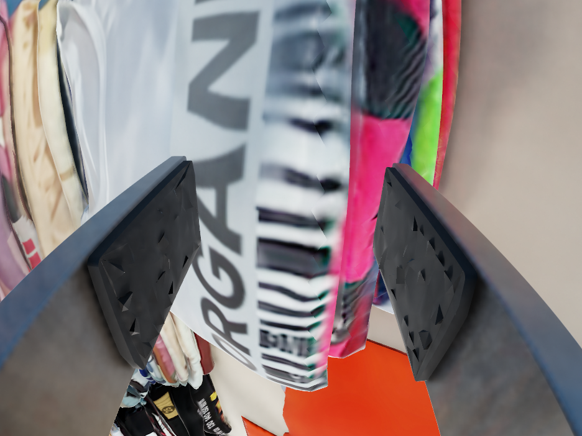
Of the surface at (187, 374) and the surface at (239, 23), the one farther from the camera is the surface at (187, 374).
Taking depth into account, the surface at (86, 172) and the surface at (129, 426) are 449 mm apart.
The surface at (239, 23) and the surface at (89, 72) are 141 mm apart.
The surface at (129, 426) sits 397 mm from the camera.
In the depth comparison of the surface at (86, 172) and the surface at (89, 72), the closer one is the surface at (89, 72).
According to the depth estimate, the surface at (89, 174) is 191 mm from the camera.
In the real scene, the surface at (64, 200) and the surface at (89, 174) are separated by 87 mm, point to point.
